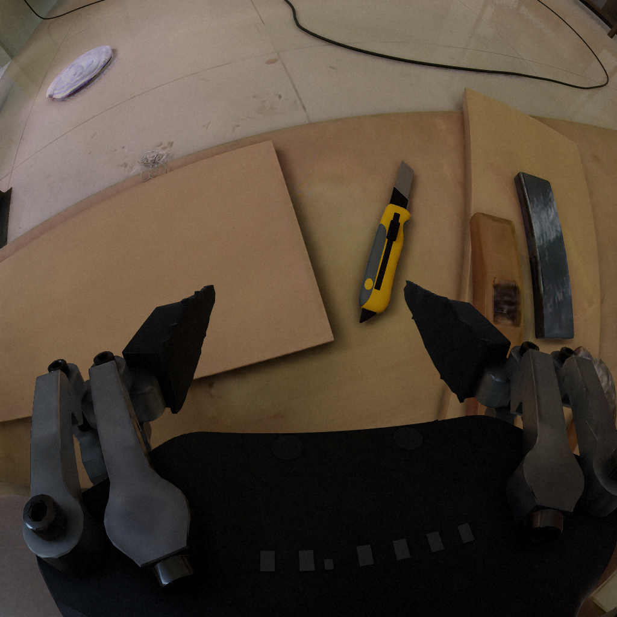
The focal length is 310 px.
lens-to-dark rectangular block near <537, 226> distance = 29.7cm
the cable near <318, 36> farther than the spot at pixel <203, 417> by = 11.2cm
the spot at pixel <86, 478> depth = 28.1cm
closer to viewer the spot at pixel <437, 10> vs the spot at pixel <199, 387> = the spot at pixel <199, 387>
